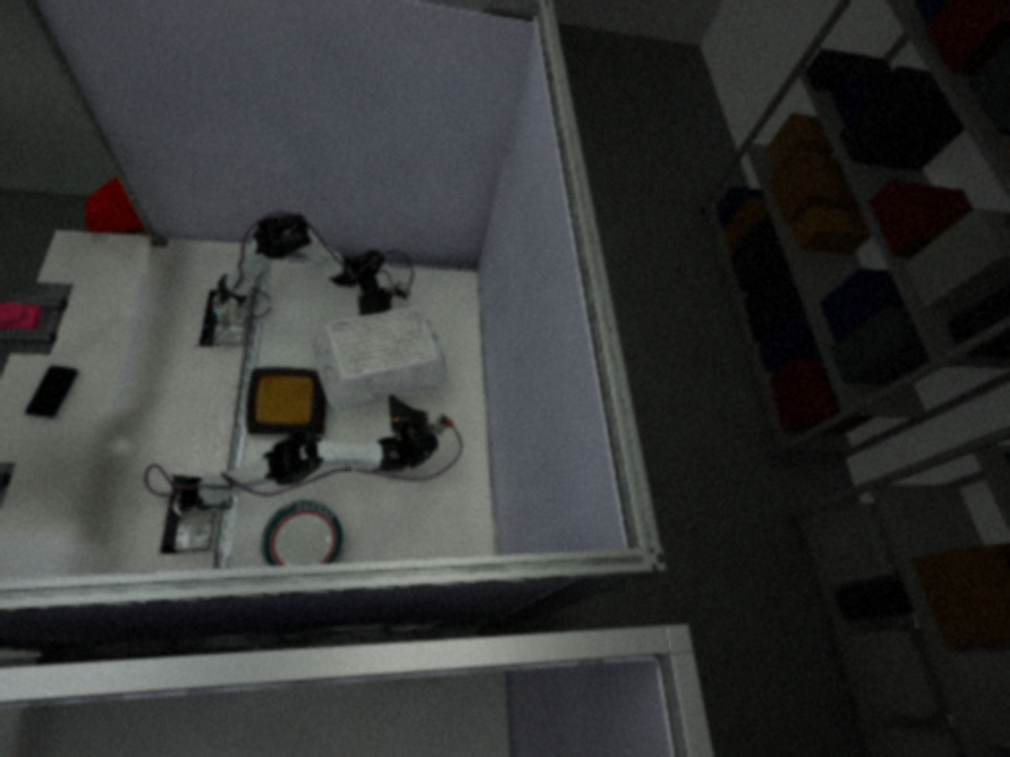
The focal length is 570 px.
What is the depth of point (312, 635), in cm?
148.2
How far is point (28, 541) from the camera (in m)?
1.411
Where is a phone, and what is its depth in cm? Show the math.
Position in the image: (58, 385)
Edges: (39, 417), (64, 366)
Size in the image = √((64 - 39)² + (417 - 366)²) = 57 px
Real size ≈ 15.6 cm
Depth = focal length · real size / size in the image = 570 · 15.6 / 57 = 156.0 cm
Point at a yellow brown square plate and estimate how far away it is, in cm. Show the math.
Position in the image: (283, 405)
Edges: (247, 399), (321, 399)
Size in the image = 321 - 247 = 74 px
Real size ≈ 20.6 cm
Depth = focal length · real size / size in the image = 570 · 20.6 / 74 = 158.7 cm
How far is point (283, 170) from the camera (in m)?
1.665
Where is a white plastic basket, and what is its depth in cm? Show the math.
Position in the image: (344, 397)
Edges: (317, 370), (439, 343)
Size in the image = √((439 - 317)² + (370 - 343)²) = 125 px
Real size ≈ 35.3 cm
Depth = focal length · real size / size in the image = 570 · 35.3 / 125 = 161.0 cm
